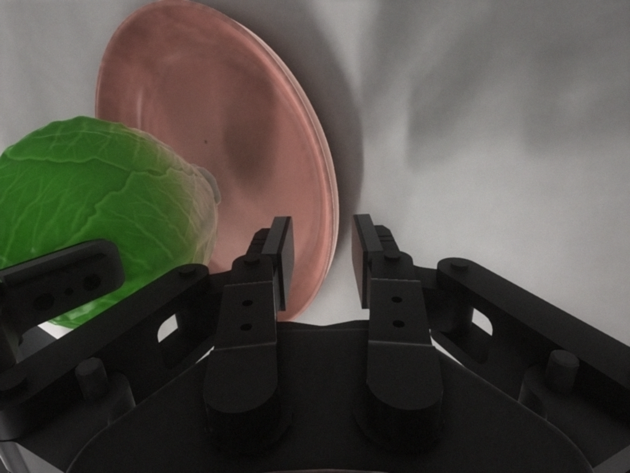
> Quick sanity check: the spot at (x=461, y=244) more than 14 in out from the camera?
Nope.
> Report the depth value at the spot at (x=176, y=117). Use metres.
~0.262 m.
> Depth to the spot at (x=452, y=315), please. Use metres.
~0.112 m.
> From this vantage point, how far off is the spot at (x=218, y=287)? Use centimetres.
~11.5 cm.
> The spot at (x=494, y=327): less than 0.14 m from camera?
Yep.
